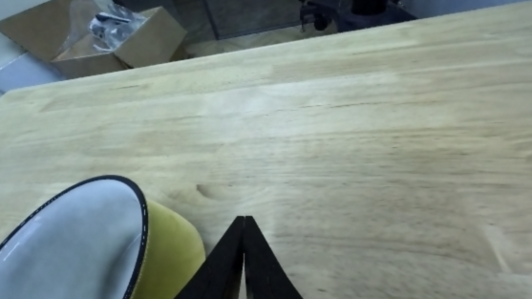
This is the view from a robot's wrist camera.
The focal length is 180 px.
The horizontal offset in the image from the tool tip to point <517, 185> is 7.8 inches right.
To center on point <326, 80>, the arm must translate right.
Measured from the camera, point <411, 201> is 5.7 inches away.
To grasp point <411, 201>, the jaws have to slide right.
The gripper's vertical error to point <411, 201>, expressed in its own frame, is 0.5 inches down.
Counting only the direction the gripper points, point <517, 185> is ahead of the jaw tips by 1.4 inches.
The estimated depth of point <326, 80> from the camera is 9.9 inches.
